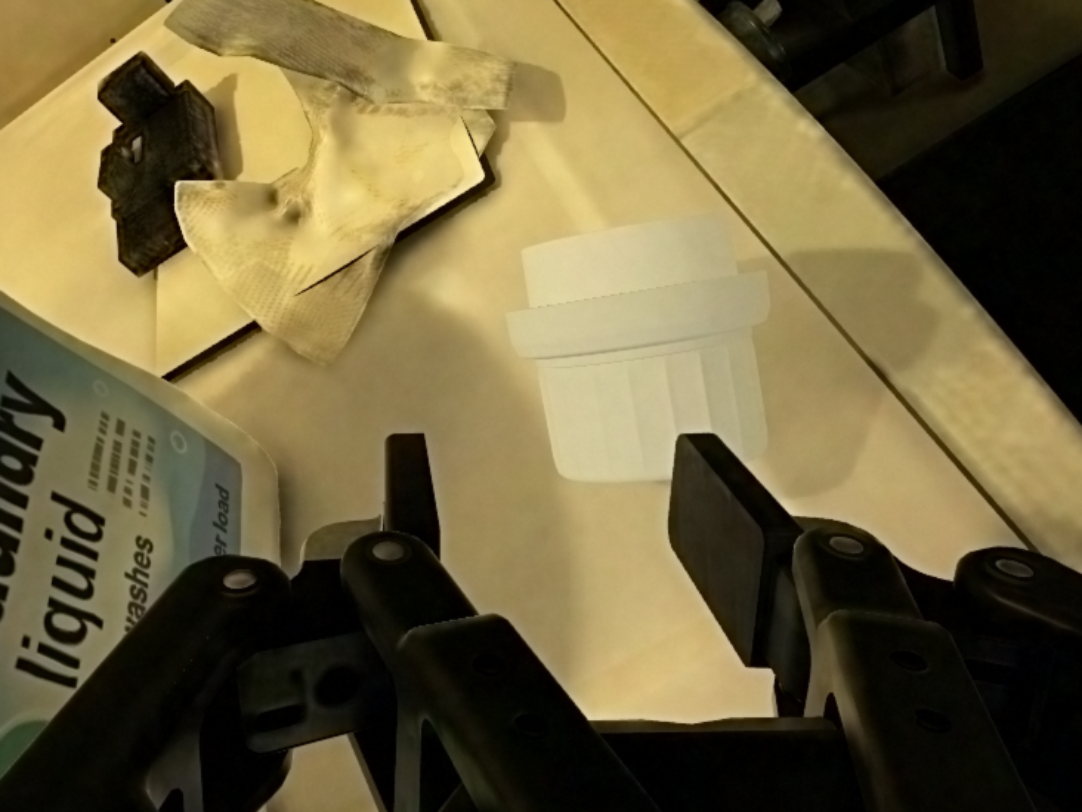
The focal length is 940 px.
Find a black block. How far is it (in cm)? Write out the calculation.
Position in the image: (152, 127)
Opposite edges: (99, 169), (219, 153)
Size in the image = √((219 − 99)² + (169 − 153)²) = 121 px
True size ≈ 6.6 cm
Depth = focal length × true size / size in the image = 940 × 6.6 / 121 = 51.3 cm
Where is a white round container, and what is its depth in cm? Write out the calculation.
Position in the image: (633, 363)
Opposite edges: (624, 226), (668, 478)
Size in the image = √((668 − 624)² + (478 − 226)²) = 256 px
True size ≈ 6.4 cm
Depth = focal length × true size / size in the image = 940 × 6.4 / 256 = 23.5 cm
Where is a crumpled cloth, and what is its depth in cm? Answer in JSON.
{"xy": [358, 147], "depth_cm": 46.4}
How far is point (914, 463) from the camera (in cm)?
25.0
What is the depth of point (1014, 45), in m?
1.517
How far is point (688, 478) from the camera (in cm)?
16.0
